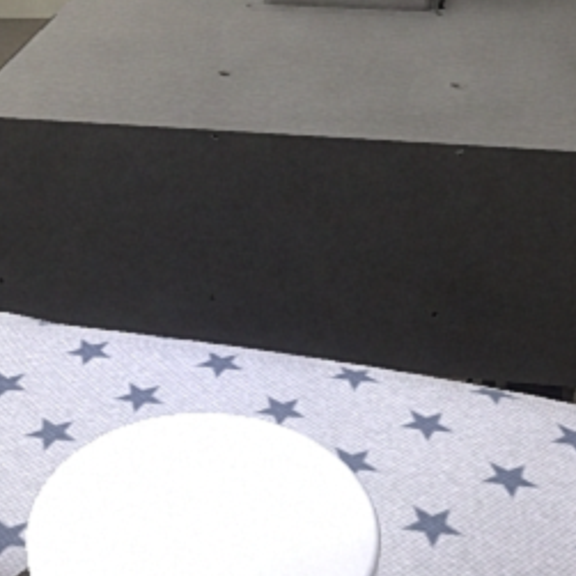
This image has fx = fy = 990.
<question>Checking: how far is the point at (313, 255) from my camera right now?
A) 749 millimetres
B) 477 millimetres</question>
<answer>A)</answer>
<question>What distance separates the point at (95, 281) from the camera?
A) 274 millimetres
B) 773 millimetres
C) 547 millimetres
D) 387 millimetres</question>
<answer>B)</answer>
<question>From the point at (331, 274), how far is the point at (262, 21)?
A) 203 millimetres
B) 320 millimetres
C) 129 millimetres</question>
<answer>B)</answer>
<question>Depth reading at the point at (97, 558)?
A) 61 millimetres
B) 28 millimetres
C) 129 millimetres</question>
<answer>C)</answer>
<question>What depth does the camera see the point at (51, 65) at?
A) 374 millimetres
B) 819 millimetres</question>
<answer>B)</answer>
